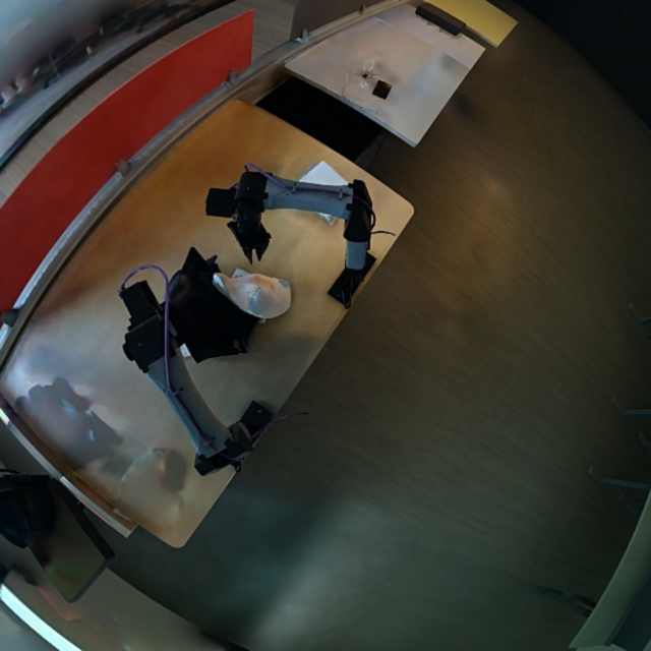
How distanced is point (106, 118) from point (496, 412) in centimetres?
250.7

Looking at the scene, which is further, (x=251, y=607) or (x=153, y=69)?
(x=251, y=607)

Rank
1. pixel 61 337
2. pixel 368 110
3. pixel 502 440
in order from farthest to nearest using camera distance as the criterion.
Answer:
pixel 502 440, pixel 368 110, pixel 61 337

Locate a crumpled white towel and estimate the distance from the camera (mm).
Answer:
(262, 288), 935 mm

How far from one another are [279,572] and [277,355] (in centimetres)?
142.0

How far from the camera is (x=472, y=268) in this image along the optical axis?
209.3cm

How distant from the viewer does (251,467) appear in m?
1.608

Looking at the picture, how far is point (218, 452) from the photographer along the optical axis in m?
0.491

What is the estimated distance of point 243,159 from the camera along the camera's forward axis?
1112 millimetres

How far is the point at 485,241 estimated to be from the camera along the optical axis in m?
2.164

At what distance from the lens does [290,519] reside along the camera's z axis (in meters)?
1.589

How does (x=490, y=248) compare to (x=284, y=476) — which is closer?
(x=284, y=476)

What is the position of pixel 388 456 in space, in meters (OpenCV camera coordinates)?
(0.357, 0.746, 1.755)

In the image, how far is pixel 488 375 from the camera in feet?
6.466

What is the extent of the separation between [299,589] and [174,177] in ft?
7.208

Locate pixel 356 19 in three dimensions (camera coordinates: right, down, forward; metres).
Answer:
(0.191, -1.887, 1.404)

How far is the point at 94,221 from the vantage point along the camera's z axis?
0.932m

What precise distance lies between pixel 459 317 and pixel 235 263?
1511mm
